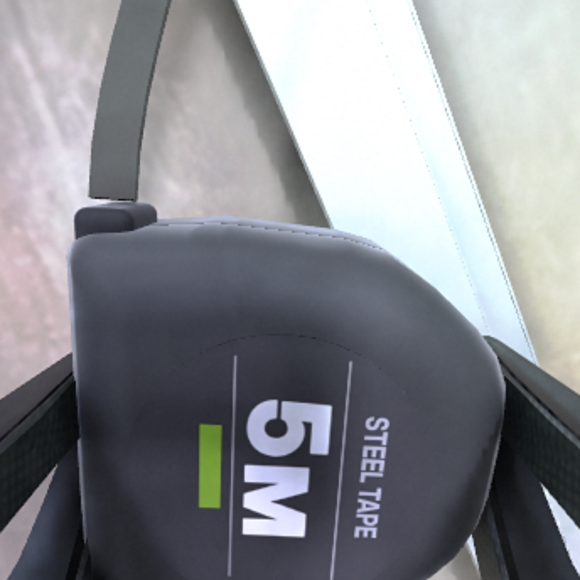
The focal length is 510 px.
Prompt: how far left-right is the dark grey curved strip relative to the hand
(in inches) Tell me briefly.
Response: Should be 0.9 in to the left.

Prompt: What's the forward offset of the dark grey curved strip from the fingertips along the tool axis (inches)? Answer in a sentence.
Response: The dark grey curved strip is 0.9 in ahead.

